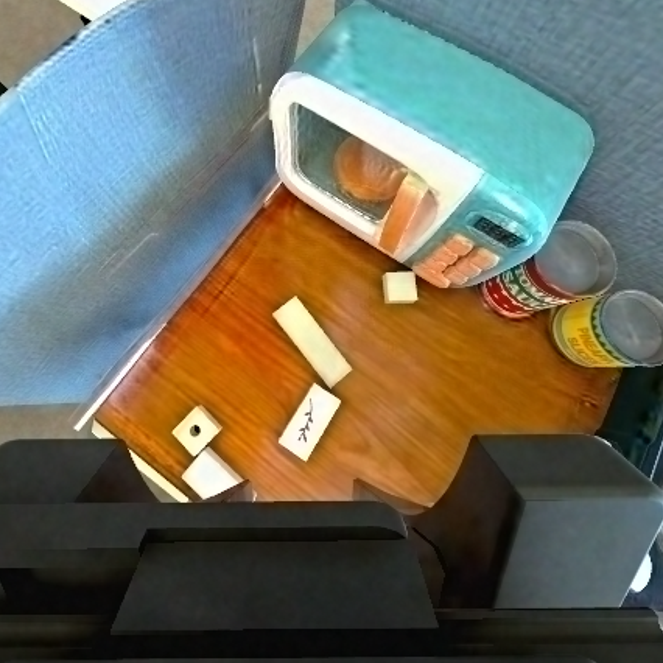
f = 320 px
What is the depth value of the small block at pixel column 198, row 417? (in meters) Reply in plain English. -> Seen from the camera, the small block at pixel column 198, row 417 lies at a depth of 0.295 m.
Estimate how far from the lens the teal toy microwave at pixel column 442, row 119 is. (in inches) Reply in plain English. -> From the lens, the teal toy microwave at pixel column 442, row 119 is about 7.8 in away.
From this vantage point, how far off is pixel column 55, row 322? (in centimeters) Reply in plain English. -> The estimated depth of pixel column 55, row 322 from the camera is 37.1 cm.
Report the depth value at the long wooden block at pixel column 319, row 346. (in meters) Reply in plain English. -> Relative to the camera, the long wooden block at pixel column 319, row 346 sits at a depth of 0.321 m.
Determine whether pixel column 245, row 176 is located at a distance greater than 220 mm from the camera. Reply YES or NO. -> YES
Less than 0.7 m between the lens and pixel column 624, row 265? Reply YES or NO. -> YES
